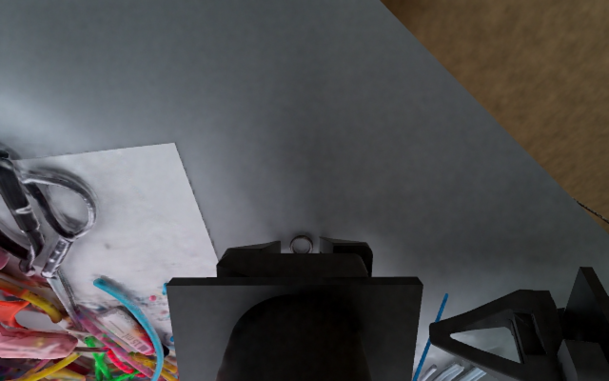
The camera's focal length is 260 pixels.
- camera proximity the small tube at pixel 124,322 vs the large scissors at pixel 61,251: large scissors
- the curved light blue pipe cleaner at pixel 102,282 depth (from camera) (cm): 21.1
- the pink pipe cleaner at pixel 84,321 to the small tube at pixel 124,322 straight line (cm): 3.4
- the pink hot glue gun at pixel 32,338 camera distance (cm): 20.5
- sensor-to-pink pipe cleaner at pixel 84,321 distance (cm): 23.6
